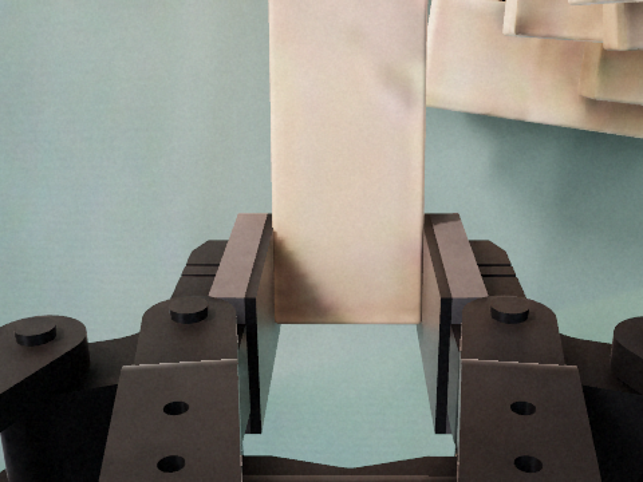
Input: Work out how far pixel [575, 340] is from the camera's viewpoint.
[1] 60 millimeters
[2] 120 millimeters
Output: 2
Input: closer to camera: pixel [576, 425] or pixel [4, 200]?
[1] pixel [576, 425]
[2] pixel [4, 200]
Output: 1
Input: Verify: pixel [437, 99] has smaller depth from the camera than pixel [192, 269].
[1] No
[2] Yes
Output: 1
Input: Is the separation between pixel [288, 64] and the camera under 280 millimeters?
[1] Yes
[2] No
Output: 1
Input: How far away from the viewer does pixel [54, 450] sit?
[1] 194 millimeters
[2] 112 millimeters
Output: 2
